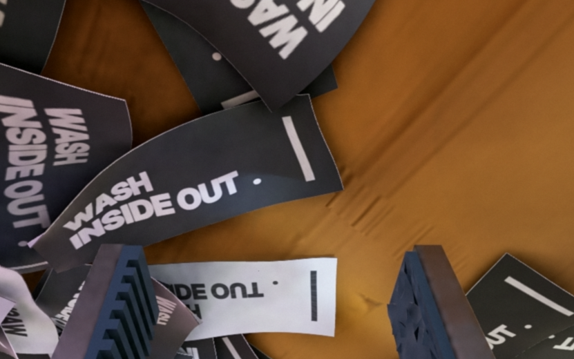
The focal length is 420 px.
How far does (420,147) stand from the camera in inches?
5.21

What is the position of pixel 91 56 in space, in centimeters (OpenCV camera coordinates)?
(-5.4, -3.4, 11.4)

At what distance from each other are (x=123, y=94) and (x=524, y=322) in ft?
0.549

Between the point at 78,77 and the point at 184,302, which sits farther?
the point at 184,302

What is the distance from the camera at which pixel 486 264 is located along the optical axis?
0.161 m

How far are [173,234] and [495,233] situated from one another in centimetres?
11.1

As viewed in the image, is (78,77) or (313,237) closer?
(78,77)

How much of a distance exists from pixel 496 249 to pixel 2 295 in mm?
170

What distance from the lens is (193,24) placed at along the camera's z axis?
10.1 centimetres

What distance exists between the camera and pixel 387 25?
0.368 ft

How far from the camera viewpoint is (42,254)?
4.53 inches

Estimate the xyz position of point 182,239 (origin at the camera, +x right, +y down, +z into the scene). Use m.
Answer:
(-0.038, 0.022, 0.151)

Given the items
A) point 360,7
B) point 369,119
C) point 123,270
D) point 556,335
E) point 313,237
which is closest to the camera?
point 123,270

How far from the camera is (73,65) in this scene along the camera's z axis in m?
0.115

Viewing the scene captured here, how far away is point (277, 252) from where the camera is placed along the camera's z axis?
15.5 centimetres

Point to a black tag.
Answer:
(525, 313)

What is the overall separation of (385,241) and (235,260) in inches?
2.17

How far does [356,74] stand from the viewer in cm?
11.9
